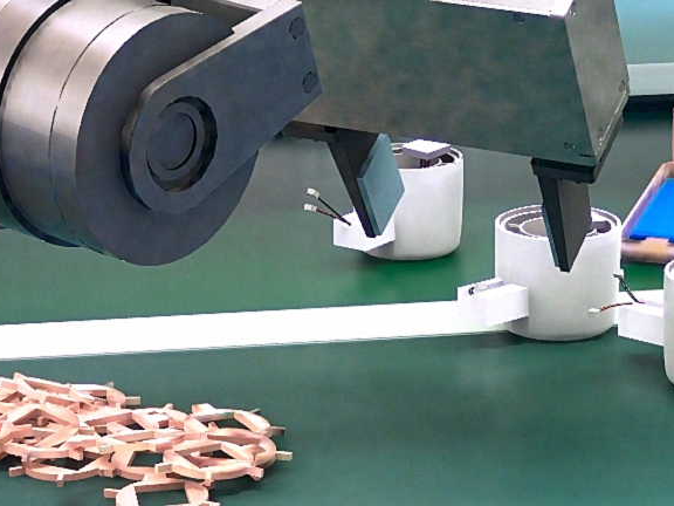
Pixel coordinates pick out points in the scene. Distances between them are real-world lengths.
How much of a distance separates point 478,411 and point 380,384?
0.187 ft

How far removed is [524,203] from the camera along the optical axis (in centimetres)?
142.5

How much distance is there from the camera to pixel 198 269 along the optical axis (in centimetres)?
130.4

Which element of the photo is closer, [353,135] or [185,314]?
[353,135]

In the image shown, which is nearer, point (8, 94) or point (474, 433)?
point (8, 94)

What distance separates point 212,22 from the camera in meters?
0.594

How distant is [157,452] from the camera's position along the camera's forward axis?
102.0 centimetres

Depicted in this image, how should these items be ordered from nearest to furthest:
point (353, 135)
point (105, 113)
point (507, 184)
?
point (105, 113)
point (353, 135)
point (507, 184)

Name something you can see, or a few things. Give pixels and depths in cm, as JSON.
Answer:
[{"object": "pink ring", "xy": [128, 496], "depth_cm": 96.7}, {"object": "white rail", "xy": [252, 326], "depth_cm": 118.5}]

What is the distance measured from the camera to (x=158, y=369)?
1.126 m

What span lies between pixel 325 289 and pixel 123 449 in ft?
0.974

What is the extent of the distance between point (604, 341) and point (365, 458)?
0.625 ft

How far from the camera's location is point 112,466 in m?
0.998

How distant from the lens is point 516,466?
100.0 cm

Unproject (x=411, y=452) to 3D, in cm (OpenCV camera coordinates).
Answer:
(3.2, 8.6, 101.7)

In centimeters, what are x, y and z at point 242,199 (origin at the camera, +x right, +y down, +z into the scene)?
(-5.7, -3.2, 144.3)

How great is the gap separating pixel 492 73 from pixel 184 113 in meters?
0.347

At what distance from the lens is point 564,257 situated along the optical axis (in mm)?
1007
